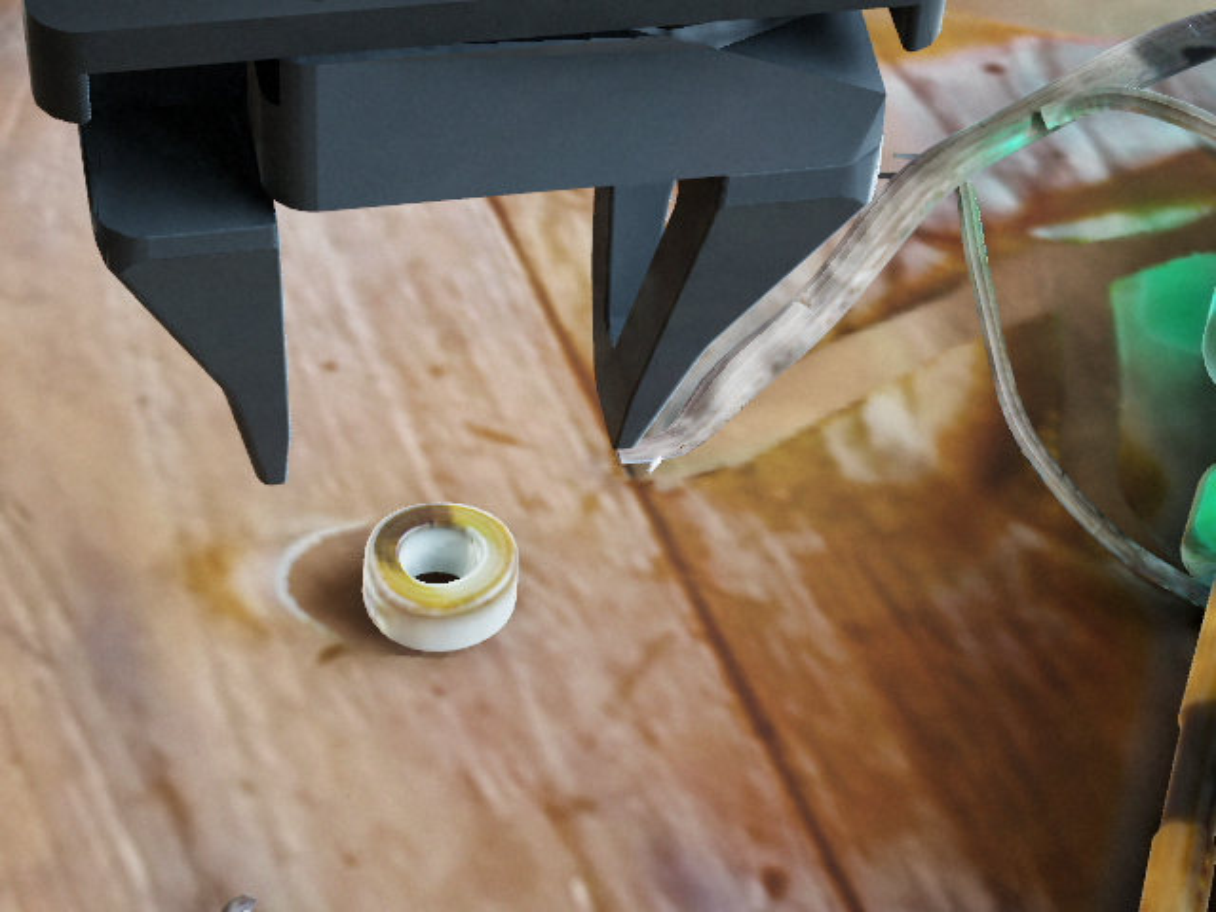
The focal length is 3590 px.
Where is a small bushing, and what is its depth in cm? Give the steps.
Position in the image: (439, 529)
Edges: (363, 577), (516, 577)
Size in pixels = 516 - 363 = 153 px
Real size ≈ 2.1 cm
Depth = focal length · real size / size in pixels = 3590 · 2.1 / 153 = 49.3 cm
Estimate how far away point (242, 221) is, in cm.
40.0
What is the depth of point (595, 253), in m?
0.477
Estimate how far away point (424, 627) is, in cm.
49.2
